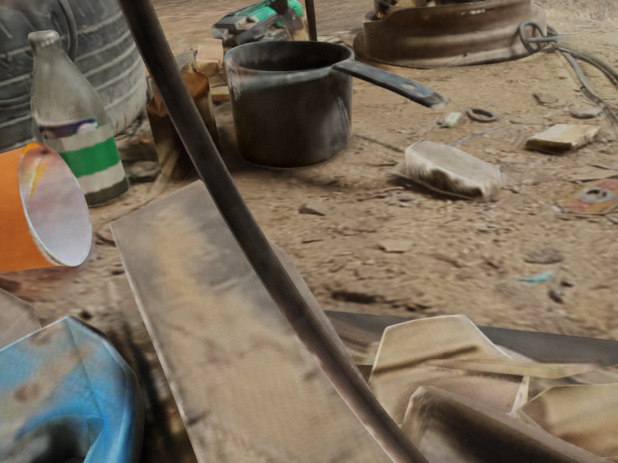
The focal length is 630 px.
Operator: Check: the dark metal pot located at (283, 117) nearer than 240 mm to camera?
Robot: No.
Operator: What is the true 3D distance from the dark blade located at (551, 360) to the bottle located at (66, 109)? (in millimeters)
Robot: 459 mm.
Operator: I need to know: is the dark blade located at (551, 360) over 300 mm from the camera?
Robot: No.
Operator: what is distance between the dark metal pot located at (283, 117) and the pale stone located at (438, 162)
(in millimeters)
Robot: 153 mm.
Operator: depth from camera for point (97, 199)
(in millimeters)
Robot: 579 mm.
Operator: I want to know how far the bottle located at (66, 109) is from the camera. (in millimeters)
Robot: 546 mm.
